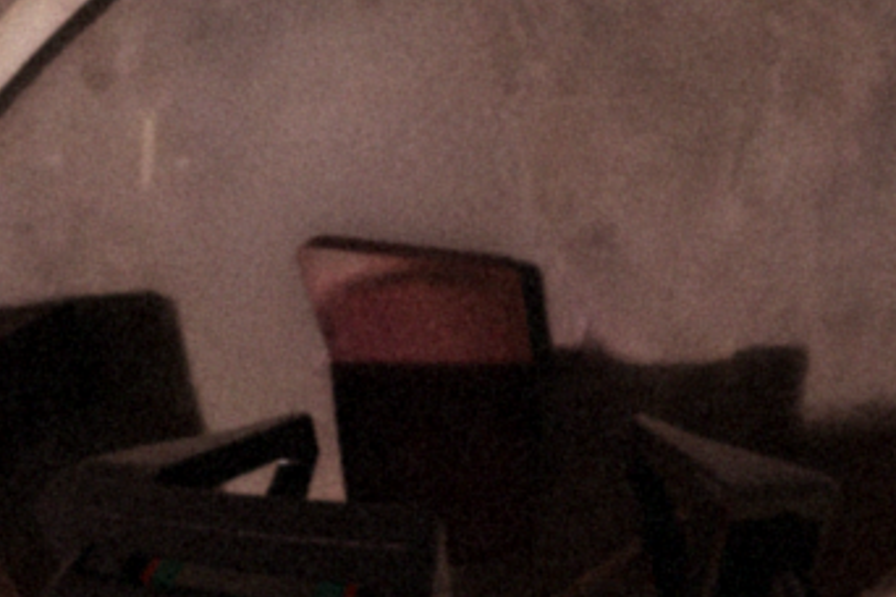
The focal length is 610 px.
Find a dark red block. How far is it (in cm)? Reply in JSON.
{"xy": [444, 325], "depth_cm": 15.5}
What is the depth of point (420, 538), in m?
0.07
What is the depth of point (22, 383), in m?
0.14
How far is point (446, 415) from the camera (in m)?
0.16
